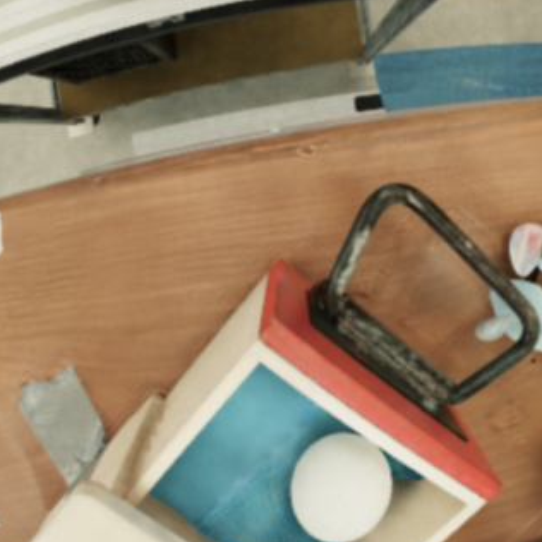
Which of the white egg seen at <321, 493> or the grey tape seen at <66, 407> is the shorter distance from the camera?
white egg
From this vantage point, how far off is pixel <355, 325>? Answer in mm. Number only.
199
Could you estimate how much farther pixel <354, 24> is from the camera than pixel <261, 189>? Answer in mm. Number only.
429
Depth reading at pixel <76, 48>? Answer in mm. Number only.
252
If I'm looking through this camera, how far away is pixel <136, 211>? Answer in mm. Number only.
239
How far does the camera sit from pixel <244, 479>? Answer in mm. Number only.
217
